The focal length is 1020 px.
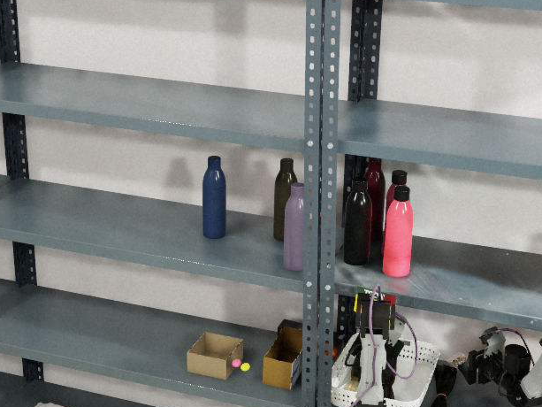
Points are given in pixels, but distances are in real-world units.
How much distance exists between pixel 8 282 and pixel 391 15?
5.235ft

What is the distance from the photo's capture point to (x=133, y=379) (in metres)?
2.930

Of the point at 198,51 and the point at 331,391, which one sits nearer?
the point at 331,391

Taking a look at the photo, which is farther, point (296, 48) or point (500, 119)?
point (296, 48)

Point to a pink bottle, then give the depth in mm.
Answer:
(397, 249), 2605 mm

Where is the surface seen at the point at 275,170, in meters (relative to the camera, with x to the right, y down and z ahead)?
(0.013, -0.096, 2.978)

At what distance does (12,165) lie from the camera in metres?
3.246

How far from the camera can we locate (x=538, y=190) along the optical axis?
107.42 inches

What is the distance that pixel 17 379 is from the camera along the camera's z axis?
11.702ft

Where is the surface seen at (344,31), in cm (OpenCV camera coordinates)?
(19.8, -46.4, 276.2)

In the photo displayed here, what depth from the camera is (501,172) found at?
2345 millimetres

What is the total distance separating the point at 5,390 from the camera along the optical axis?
11.475 feet

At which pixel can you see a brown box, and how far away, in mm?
[286,364], 2825 mm

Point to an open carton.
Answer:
(205, 354)

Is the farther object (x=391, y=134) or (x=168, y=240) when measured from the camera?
(x=168, y=240)

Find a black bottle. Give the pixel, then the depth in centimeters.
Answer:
(355, 225), 264.6 centimeters

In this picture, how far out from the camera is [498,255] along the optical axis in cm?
276.8

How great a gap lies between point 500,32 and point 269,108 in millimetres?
631

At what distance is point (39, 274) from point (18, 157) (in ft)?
1.350

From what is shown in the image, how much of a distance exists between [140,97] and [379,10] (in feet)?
2.259

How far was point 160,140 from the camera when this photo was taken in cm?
307.7
